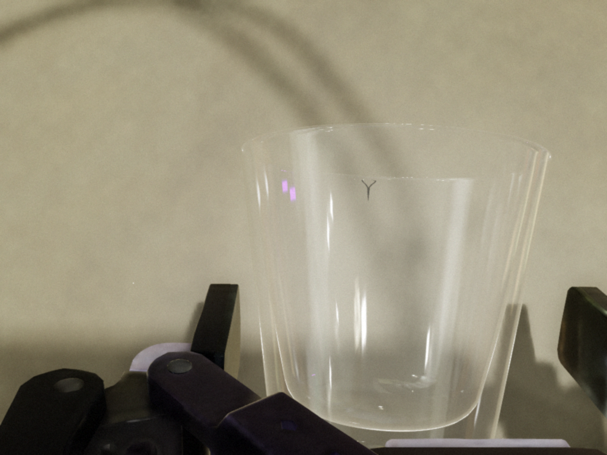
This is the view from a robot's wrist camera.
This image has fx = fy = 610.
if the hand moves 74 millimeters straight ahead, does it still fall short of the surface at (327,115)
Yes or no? No
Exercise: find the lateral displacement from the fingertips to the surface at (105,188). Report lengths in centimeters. That's 8.5 centimeters left.
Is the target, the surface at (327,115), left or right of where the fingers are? I'd say left.
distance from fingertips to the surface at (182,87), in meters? Estimated at 0.094 meters.
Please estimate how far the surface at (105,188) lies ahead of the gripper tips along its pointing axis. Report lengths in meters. Approximately 0.030 meters.
